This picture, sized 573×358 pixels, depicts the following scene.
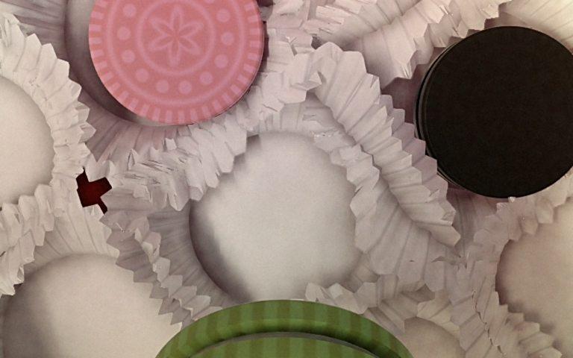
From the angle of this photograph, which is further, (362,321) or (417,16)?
(417,16)

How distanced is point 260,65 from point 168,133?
2.8 cm

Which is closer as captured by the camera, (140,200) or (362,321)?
(362,321)

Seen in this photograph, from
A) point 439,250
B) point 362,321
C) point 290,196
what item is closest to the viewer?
point 362,321

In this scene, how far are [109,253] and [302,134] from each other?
57 millimetres

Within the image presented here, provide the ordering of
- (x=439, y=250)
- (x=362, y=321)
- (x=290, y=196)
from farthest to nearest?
(x=290, y=196)
(x=439, y=250)
(x=362, y=321)

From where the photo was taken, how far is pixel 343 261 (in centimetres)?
17.2

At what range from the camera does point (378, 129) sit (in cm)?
14.8

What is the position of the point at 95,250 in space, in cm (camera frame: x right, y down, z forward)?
(-4.8, 1.8, 16.8)

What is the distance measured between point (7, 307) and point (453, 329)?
0.11 meters

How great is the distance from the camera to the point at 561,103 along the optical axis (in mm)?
157

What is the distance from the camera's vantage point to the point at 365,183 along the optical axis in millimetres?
157

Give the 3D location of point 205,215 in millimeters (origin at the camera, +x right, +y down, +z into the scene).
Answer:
(-21, 9, 171)

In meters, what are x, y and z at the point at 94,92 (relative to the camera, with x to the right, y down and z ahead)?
(-0.048, -0.022, 0.167)

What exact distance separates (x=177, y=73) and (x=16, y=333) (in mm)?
80

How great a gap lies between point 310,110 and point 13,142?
0.08 metres

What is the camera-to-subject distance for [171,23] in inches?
6.09

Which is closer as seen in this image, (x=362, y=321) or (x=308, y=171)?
(x=362, y=321)

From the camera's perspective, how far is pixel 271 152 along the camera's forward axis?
6.69 inches

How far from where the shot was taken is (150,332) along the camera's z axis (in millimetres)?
174

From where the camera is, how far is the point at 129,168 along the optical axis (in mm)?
158

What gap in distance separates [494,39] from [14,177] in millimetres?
122

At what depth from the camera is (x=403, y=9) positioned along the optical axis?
0.16 m
